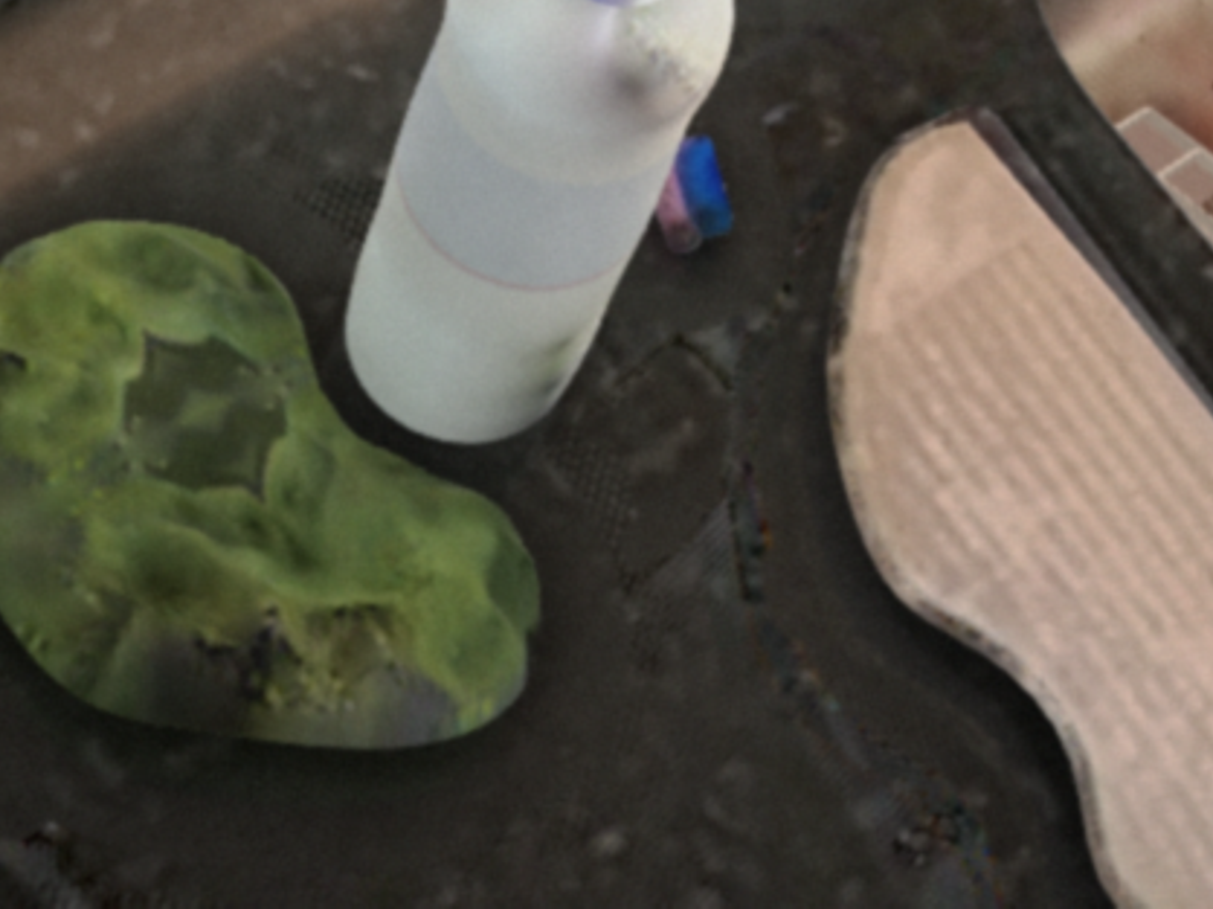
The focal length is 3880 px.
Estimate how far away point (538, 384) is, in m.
0.963
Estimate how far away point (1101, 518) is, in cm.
100.6
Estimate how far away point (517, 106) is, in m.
0.836
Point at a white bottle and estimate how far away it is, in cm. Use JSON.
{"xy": [564, 152], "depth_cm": 84.8}
